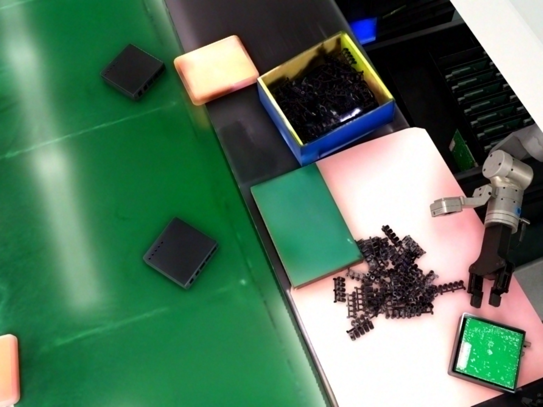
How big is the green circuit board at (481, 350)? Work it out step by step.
Real span ≈ 10.2 cm
Opposite edges: (459, 344), (518, 361)
Apparent span = sqrt((518 - 459)^2 + (361 - 344)^2) = 61 px
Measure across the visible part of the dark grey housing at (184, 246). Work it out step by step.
Real span ≈ 11.4 cm
Opposite edges: (164, 275), (197, 229)
Apparent span = sqrt((197 - 164)^2 + (275 - 229)^2) = 57 px
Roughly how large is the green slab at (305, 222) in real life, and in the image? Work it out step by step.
Real span ≈ 23.1 cm
Opposite edges: (285, 173), (329, 276)
Apparent span = sqrt((329 - 285)^2 + (276 - 173)^2) = 112 px
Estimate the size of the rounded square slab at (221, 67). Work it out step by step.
Real span ≈ 16.2 cm
Opposite edges: (183, 83), (249, 56)
Apparent span = sqrt((249 - 183)^2 + (83 - 56)^2) = 71 px
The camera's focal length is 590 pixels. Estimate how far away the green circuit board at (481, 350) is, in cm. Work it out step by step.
Distance = focal length * real span / apparent span = 590 * 10.2 / 61 = 98.7 cm
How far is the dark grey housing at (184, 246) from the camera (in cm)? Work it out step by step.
Distance = focal length * real span / apparent span = 590 * 11.4 / 57 = 118.0 cm
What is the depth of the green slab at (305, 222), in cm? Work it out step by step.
Distance = focal length * real span / apparent span = 590 * 23.1 / 112 = 121.7 cm
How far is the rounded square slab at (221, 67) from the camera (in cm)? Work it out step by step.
Distance = focal length * real span / apparent span = 590 * 16.2 / 71 = 134.6 cm
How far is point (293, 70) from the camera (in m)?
1.290
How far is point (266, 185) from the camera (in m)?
1.185
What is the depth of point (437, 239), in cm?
114.1
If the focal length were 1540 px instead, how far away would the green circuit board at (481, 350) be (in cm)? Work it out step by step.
Distance = focal length * real span / apparent span = 1540 * 10.2 / 61 = 257.5 cm
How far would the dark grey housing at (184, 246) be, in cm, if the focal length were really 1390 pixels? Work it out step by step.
Distance = focal length * real span / apparent span = 1390 * 11.4 / 57 = 278.0 cm
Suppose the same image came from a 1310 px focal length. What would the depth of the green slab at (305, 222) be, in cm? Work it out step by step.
Distance = focal length * real span / apparent span = 1310 * 23.1 / 112 = 270.2 cm
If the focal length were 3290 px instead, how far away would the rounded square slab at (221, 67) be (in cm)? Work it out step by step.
Distance = focal length * real span / apparent span = 3290 * 16.2 / 71 = 750.7 cm
